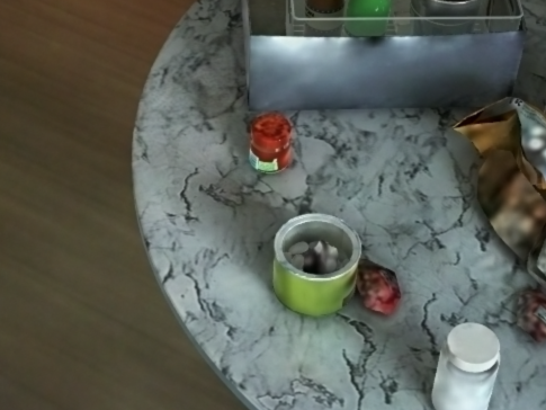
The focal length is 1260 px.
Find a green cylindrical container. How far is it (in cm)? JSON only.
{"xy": [318, 286], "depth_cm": 123.3}
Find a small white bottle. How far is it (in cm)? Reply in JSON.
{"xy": [467, 401], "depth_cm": 115.2}
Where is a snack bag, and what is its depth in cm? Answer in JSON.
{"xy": [531, 144], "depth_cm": 134.3}
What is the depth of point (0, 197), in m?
2.39
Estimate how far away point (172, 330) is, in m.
2.18
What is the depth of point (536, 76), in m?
1.52
